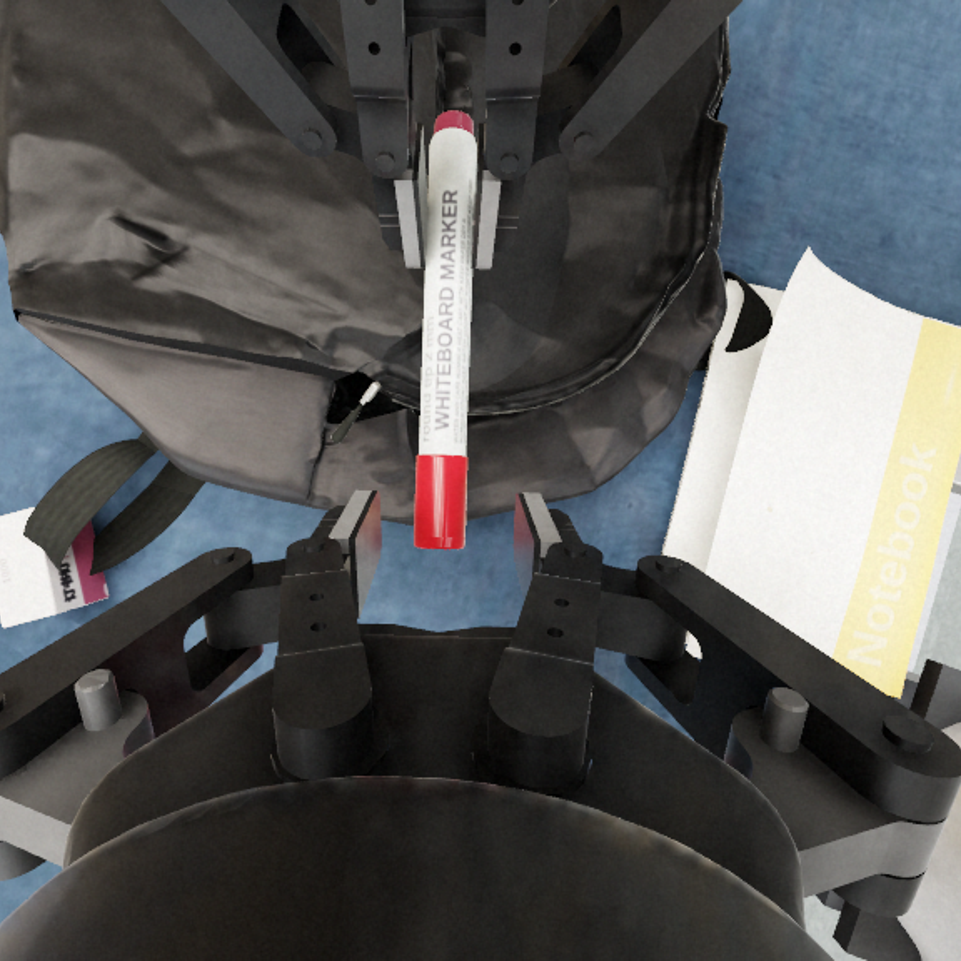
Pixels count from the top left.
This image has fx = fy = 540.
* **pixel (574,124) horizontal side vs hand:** right
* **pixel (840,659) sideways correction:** 221 mm to the right
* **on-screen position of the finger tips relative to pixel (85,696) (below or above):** above
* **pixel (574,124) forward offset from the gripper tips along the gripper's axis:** 5 mm
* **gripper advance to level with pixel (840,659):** 119 mm
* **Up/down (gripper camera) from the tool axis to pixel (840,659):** down
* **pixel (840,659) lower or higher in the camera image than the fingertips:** lower
